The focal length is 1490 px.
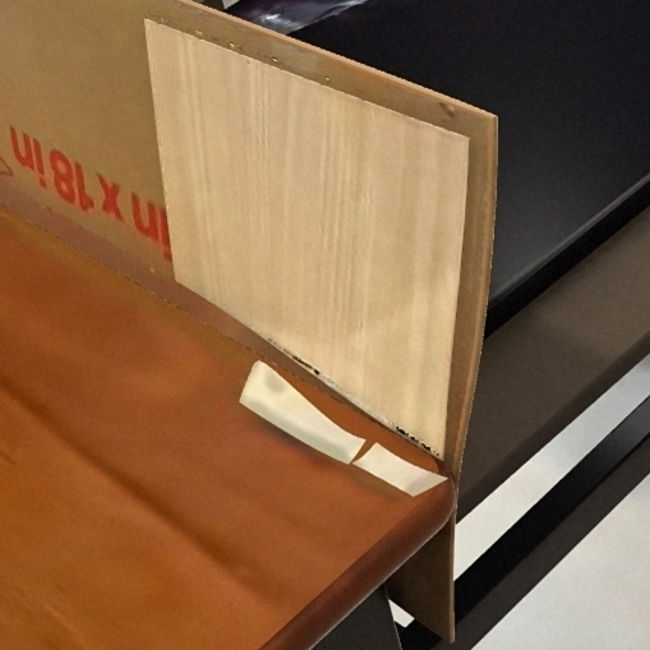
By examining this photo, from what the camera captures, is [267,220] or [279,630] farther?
[267,220]

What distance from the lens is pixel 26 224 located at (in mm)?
861

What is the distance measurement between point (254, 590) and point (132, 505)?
0.082 metres

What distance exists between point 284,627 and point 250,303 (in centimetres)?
19.4

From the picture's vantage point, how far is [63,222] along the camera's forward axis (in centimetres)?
88.0

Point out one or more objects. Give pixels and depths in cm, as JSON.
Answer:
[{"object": "masking tape", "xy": [270, 388], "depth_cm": 70.4}, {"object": "light wood grain board", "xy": [330, 192], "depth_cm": 66.0}]

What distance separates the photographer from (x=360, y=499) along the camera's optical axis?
25.60 inches

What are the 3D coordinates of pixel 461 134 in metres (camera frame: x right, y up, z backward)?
(0.054, 0.075, -0.591)

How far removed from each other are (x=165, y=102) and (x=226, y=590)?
0.251 m

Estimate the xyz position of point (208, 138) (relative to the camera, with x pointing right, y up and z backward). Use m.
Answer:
(-0.056, 0.090, -0.721)

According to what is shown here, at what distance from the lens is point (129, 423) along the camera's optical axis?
28.18 inches

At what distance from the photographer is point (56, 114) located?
0.833 m

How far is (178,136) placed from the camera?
742mm

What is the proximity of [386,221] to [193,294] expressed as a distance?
190mm

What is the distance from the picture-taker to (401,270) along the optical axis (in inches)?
25.16

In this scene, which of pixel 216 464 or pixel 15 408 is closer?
pixel 216 464

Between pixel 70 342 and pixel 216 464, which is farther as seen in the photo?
pixel 70 342

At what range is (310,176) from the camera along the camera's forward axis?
2.190 ft
